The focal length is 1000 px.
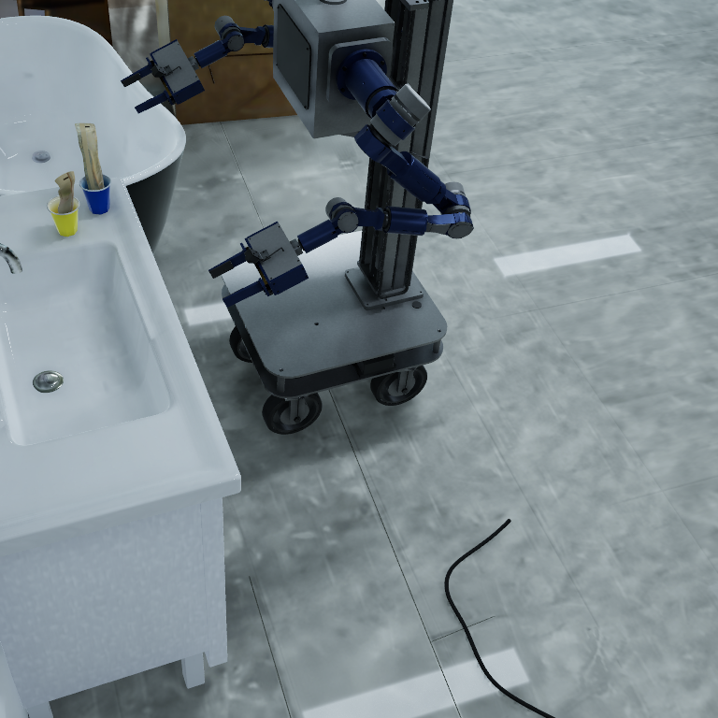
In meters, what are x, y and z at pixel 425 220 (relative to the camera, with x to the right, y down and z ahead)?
(0.149, -0.310, 2.241)

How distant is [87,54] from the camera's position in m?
3.587

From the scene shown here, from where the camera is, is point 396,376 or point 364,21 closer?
point 364,21

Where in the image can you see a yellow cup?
[67,220]

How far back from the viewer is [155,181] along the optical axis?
9.214 feet

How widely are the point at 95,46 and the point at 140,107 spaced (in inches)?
41.50

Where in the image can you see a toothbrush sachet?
[85,136]

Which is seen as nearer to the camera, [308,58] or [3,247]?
[3,247]

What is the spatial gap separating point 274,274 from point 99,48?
5.944ft

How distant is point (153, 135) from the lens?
10.566 feet

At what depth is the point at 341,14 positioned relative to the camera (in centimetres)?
219.1

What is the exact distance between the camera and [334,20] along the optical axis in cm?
217.1

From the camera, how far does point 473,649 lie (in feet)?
8.466

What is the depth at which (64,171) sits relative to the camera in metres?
3.637

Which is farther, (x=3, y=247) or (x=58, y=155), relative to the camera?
(x=58, y=155)

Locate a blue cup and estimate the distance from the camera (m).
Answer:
(103, 203), 2.431 m

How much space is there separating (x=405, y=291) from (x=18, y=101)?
1.767 m

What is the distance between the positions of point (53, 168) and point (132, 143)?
412 mm

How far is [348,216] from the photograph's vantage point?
2.164m

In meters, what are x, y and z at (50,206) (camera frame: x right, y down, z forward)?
(-0.724, -0.359, 2.359)
